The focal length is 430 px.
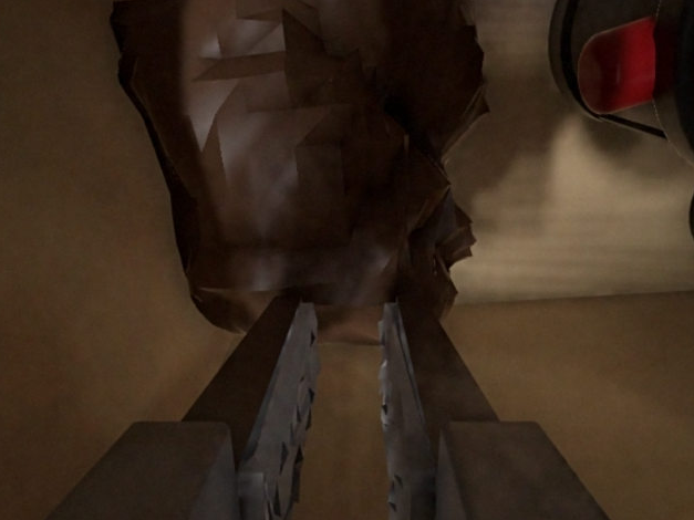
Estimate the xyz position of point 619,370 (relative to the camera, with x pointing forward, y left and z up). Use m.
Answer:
(0.081, -0.053, -0.022)

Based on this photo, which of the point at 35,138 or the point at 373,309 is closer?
the point at 35,138

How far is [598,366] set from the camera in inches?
3.25

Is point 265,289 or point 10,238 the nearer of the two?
point 10,238

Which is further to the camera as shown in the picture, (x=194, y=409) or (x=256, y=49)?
(x=256, y=49)

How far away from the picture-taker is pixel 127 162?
0.215 ft

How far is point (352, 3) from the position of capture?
0.208 ft

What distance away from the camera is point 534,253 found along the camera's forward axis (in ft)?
0.335

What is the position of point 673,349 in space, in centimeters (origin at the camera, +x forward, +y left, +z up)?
(8.5, -6.7, -1.9)

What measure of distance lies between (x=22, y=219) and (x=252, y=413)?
1.21 inches

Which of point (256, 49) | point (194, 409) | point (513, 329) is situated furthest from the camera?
point (513, 329)

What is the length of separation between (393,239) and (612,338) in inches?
2.26

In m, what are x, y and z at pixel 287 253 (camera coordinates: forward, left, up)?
(0.071, 0.010, 0.001)

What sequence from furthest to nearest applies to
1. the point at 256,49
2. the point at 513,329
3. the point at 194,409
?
1. the point at 513,329
2. the point at 256,49
3. the point at 194,409

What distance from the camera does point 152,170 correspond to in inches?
2.85

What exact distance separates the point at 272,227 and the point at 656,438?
0.070 meters

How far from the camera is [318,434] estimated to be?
0.242 ft

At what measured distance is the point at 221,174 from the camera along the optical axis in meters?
0.065

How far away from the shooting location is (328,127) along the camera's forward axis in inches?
2.47

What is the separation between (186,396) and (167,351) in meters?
0.011

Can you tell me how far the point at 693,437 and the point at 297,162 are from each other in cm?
7.5

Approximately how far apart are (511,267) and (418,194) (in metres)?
0.048

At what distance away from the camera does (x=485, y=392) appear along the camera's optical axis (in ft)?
0.260
